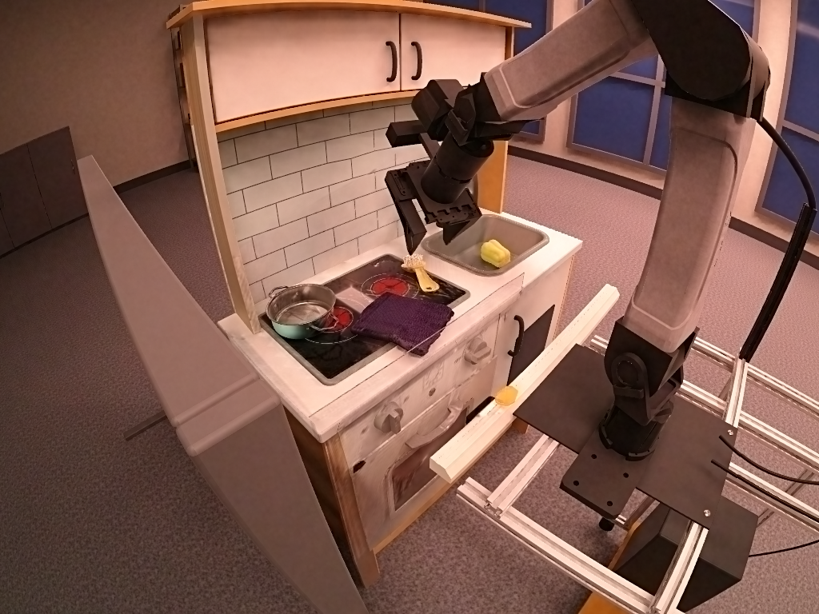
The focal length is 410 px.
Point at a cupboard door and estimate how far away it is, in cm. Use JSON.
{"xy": [322, 63], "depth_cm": 45.5}
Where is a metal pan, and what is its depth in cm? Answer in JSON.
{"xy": [315, 310], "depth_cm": 59.1}
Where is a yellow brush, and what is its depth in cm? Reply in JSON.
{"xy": [424, 281], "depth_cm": 64.9}
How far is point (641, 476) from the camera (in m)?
0.35
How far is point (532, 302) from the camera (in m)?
0.73
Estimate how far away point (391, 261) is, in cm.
71.3
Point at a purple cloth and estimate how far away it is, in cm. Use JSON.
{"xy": [393, 309], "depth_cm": 57.0}
